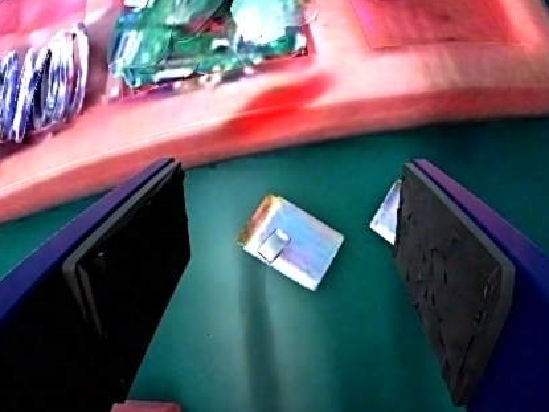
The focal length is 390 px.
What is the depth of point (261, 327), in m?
0.165
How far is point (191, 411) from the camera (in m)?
0.159
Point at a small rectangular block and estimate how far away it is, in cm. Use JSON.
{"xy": [318, 248], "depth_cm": 16.6}
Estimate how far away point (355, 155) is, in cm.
17.6
